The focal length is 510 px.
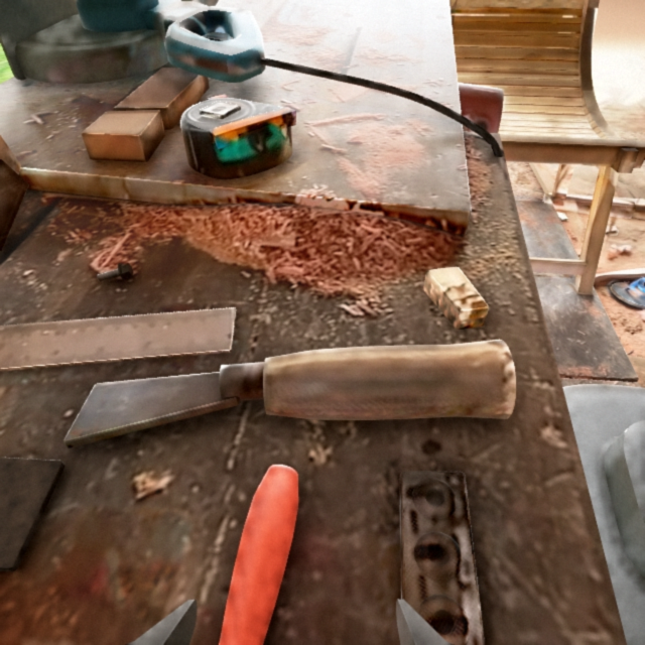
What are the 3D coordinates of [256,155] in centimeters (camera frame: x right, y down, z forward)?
(-5.3, -13.4, 40.8)

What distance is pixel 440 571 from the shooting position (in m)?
0.212

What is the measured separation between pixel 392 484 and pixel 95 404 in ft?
0.528

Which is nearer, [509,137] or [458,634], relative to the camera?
[458,634]

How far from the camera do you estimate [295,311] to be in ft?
1.098

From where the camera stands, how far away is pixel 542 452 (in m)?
0.260

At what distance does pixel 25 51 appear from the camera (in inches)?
21.94

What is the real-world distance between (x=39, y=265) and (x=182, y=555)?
25.3 centimetres

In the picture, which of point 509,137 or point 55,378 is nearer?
point 55,378

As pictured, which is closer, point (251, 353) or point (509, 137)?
point (251, 353)

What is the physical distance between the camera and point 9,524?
23.1 cm

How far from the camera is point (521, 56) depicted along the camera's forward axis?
1.721m

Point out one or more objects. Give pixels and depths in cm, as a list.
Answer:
- small wood chunk (474, 307): 31.1 cm
- ruler (113, 344): 31.2 cm
- wood handled chisel (421, 367): 25.0 cm
- wooden block (142, 130): 42.5 cm
- black tape measure (216, 143): 38.9 cm

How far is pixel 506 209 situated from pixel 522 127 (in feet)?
4.106

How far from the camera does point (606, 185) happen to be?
1465 millimetres

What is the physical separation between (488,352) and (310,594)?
0.456ft

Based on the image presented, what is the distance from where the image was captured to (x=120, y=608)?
210mm

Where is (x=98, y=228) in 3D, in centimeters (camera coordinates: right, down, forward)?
(-17.9, -7.5, 40.5)
